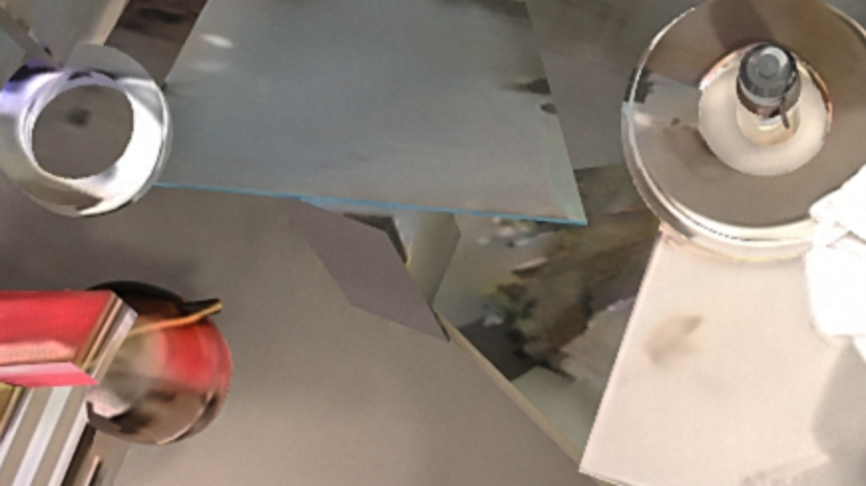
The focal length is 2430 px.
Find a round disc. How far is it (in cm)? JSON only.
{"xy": [757, 200], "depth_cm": 353.2}
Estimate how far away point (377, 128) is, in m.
3.722
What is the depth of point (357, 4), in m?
3.795
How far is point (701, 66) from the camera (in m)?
3.611
